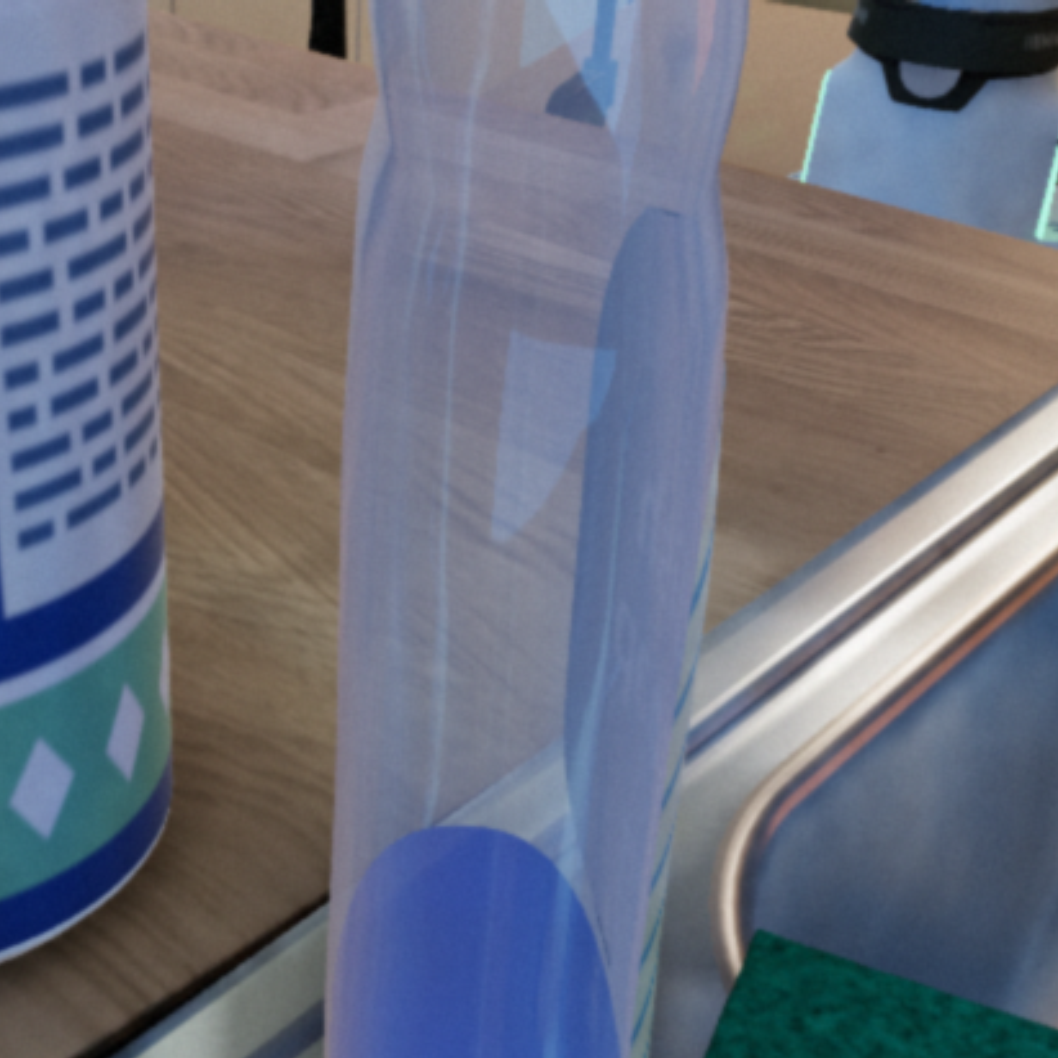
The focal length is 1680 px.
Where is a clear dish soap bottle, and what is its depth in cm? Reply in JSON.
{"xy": [487, 737], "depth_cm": 15.9}
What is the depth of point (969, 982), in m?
0.477
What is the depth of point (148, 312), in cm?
26.8
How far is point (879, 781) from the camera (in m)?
0.373
